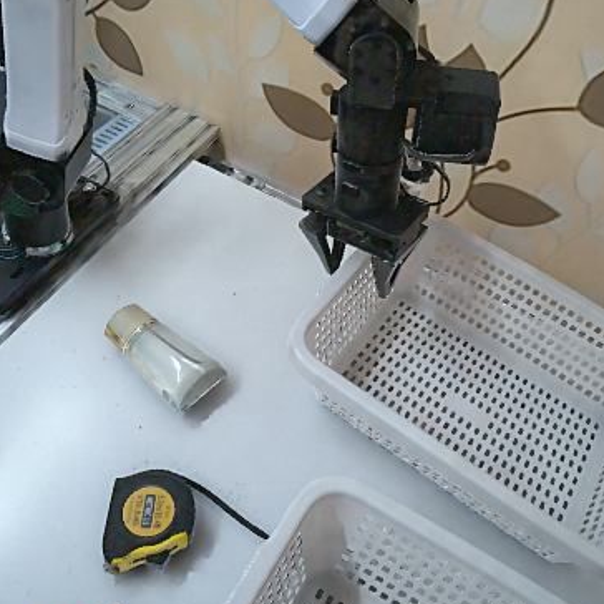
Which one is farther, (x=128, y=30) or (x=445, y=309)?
(x=128, y=30)

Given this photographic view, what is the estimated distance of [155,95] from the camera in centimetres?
92.0

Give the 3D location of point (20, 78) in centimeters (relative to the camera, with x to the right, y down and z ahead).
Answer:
(-22.7, -18.0, 52.5)

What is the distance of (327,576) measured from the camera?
0.55 metres

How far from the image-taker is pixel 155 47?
863 mm

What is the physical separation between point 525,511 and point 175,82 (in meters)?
0.69

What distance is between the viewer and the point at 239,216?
810 mm

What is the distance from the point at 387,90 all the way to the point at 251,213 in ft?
1.23

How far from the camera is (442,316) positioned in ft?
2.46

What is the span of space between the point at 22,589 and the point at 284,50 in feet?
2.04

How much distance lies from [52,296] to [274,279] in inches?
9.45

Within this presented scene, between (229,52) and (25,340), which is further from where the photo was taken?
(229,52)

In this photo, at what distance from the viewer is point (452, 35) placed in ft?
2.23

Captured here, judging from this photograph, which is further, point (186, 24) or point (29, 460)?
point (186, 24)

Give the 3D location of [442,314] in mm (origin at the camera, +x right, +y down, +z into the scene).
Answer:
(162, 14, 751)

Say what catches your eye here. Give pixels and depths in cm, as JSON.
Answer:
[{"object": "translucent bottle", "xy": [153, 345], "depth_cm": 61.6}, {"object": "white plastic basket", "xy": [440, 463], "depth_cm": 52.6}]

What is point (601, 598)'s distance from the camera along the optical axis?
586 mm

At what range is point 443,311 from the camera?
0.75 m
